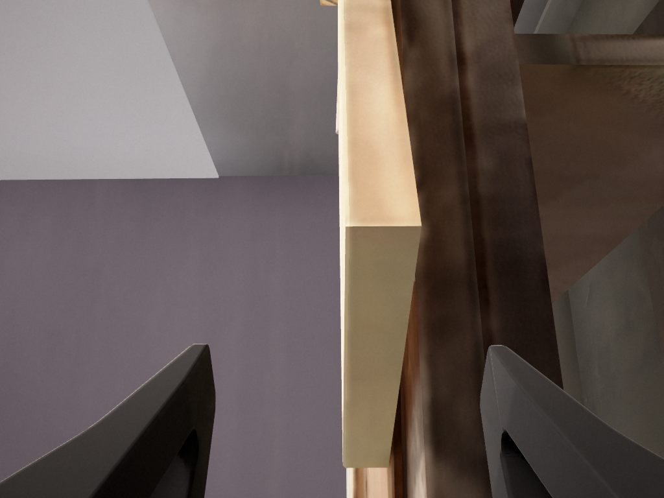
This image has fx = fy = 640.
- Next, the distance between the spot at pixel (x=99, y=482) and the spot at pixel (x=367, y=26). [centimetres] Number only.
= 18
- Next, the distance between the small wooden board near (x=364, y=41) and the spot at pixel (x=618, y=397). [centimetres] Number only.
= 179
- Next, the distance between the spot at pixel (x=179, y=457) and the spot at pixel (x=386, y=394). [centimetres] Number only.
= 11
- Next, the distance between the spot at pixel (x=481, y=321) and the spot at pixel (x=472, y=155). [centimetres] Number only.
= 6
